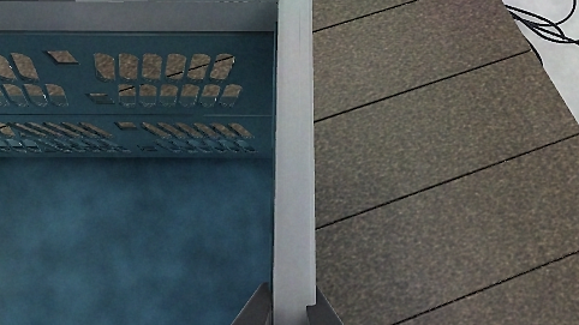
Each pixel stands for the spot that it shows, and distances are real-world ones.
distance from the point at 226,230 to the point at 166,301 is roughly 0.05 m
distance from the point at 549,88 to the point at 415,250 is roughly 0.19 m
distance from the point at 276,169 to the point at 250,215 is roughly 0.15 m
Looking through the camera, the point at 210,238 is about 0.24 m away.
